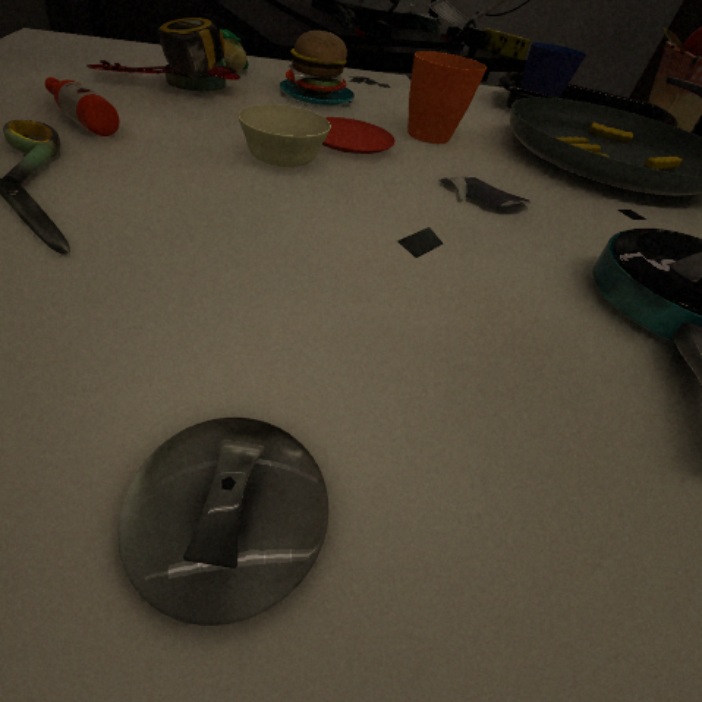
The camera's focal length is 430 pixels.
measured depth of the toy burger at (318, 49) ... 50.0 cm
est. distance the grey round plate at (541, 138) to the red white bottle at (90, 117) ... 44.7 cm
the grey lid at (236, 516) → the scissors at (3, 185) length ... 29.6 cm
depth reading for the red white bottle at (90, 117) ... 35.0 cm
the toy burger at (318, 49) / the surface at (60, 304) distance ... 45.8 cm
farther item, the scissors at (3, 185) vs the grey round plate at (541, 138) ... the grey round plate
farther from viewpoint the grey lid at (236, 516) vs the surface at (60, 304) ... the surface at (60, 304)
